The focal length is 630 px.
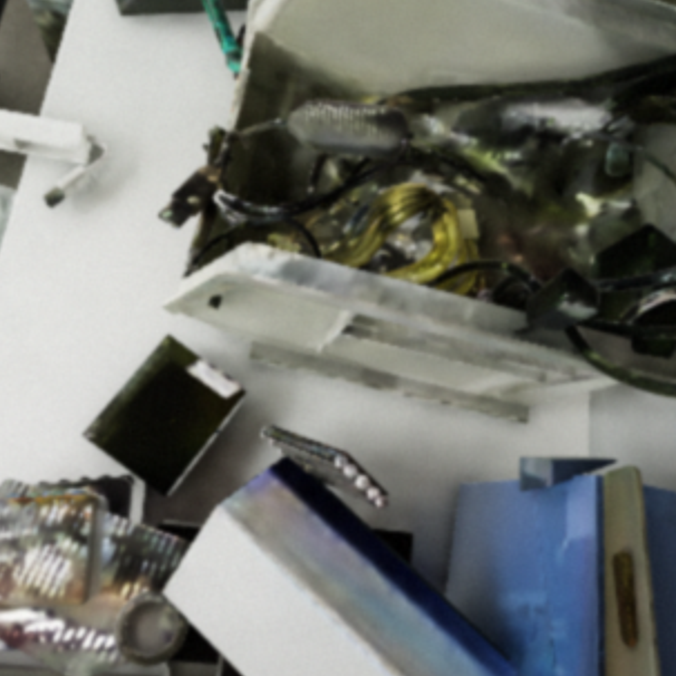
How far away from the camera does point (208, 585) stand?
294 millimetres

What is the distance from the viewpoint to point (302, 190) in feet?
1.357

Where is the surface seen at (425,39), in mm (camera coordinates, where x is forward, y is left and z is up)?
(377, -52, 179)

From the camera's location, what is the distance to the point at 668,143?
0.360 metres

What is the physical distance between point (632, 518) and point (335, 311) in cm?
16.9

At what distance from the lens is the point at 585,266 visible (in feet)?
1.188

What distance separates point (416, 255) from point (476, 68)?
0.125 metres

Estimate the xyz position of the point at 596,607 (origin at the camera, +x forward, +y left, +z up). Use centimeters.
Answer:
(25.8, -10.6, -11.0)

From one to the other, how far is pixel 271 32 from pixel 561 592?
0.357 meters

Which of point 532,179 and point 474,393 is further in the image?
point 474,393

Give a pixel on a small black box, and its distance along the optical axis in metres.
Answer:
(163, 402), 0.390 metres

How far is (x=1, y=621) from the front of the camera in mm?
301

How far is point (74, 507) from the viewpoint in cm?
31.4

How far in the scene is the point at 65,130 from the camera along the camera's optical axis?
0.424 meters

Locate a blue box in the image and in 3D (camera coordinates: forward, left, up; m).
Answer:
[583, 663], at (0.258, -0.100, -0.133)

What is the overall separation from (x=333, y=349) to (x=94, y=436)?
0.504ft

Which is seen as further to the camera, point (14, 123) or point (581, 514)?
point (14, 123)

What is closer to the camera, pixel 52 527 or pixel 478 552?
pixel 52 527

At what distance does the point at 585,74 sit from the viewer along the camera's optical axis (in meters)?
0.378
